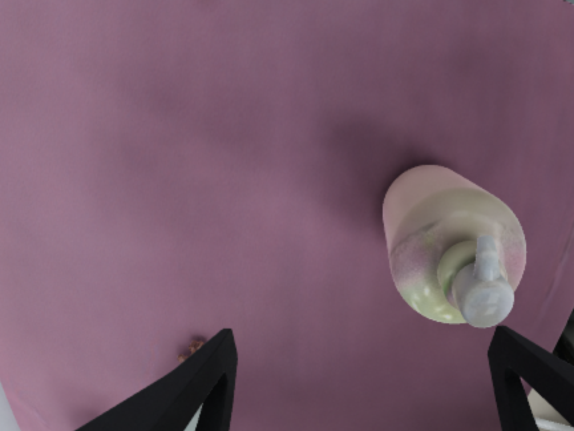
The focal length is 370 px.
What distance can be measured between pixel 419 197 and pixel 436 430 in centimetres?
31.8

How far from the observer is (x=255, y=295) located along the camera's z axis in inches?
14.10

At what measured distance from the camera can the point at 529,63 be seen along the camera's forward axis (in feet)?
0.829

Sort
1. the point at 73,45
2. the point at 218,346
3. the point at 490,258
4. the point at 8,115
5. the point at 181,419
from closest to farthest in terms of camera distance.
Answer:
the point at 181,419 → the point at 218,346 → the point at 490,258 → the point at 73,45 → the point at 8,115

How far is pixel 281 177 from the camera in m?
0.325

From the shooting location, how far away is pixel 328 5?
0.920ft

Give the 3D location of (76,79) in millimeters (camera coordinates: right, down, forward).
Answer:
(-226, -150, 343)

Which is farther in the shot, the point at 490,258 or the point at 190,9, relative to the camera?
the point at 190,9

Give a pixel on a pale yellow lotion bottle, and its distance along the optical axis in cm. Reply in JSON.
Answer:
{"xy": [436, 266], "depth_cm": 17.8}

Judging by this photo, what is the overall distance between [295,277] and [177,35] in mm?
253

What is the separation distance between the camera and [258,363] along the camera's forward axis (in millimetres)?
379

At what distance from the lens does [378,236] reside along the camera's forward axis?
1.047 feet

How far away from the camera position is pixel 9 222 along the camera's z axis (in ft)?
1.349

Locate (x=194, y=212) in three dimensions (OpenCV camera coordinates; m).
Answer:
(-0.088, -0.004, 0.350)

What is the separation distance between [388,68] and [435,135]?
67 millimetres

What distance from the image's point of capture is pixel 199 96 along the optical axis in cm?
32.2

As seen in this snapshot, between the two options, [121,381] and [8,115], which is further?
[121,381]

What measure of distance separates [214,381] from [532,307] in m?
0.334
